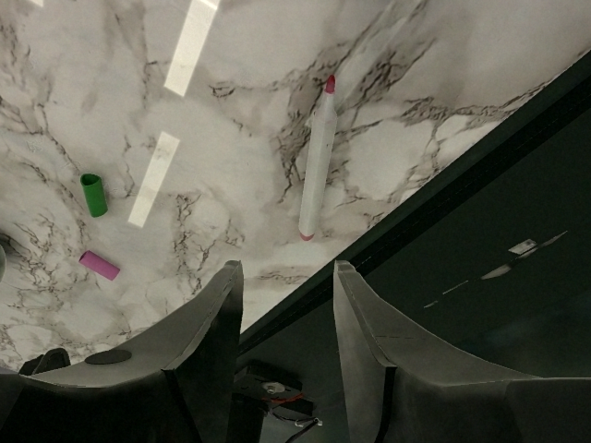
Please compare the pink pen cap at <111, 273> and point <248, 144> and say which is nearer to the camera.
point <248, 144>
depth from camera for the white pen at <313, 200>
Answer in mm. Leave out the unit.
225
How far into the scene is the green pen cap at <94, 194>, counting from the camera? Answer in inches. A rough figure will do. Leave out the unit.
10
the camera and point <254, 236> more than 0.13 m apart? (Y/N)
Y
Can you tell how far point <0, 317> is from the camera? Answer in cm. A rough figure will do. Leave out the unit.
44
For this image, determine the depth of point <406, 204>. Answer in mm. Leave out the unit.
250
